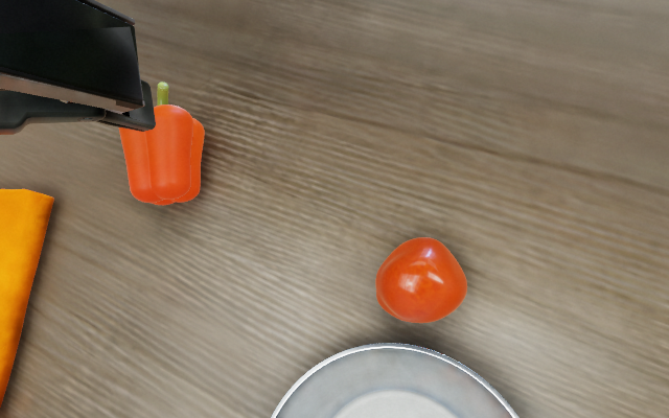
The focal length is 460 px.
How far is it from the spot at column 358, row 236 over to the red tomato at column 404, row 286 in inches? It comes to 2.4 inches.
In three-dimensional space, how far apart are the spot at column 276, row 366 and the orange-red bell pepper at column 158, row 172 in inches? About 5.1 inches, straight-line.
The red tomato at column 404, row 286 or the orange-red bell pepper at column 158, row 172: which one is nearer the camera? The red tomato is in front.
